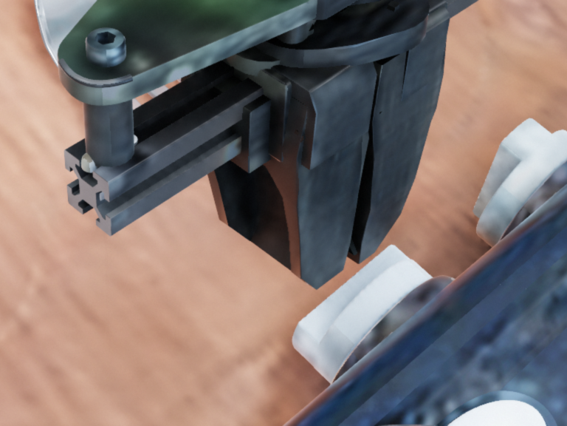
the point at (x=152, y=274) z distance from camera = 28.2 centimeters
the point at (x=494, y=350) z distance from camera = 23.3 centimeters
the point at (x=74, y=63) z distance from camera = 18.1 centimeters
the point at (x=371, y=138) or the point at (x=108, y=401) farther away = the point at (x=108, y=401)
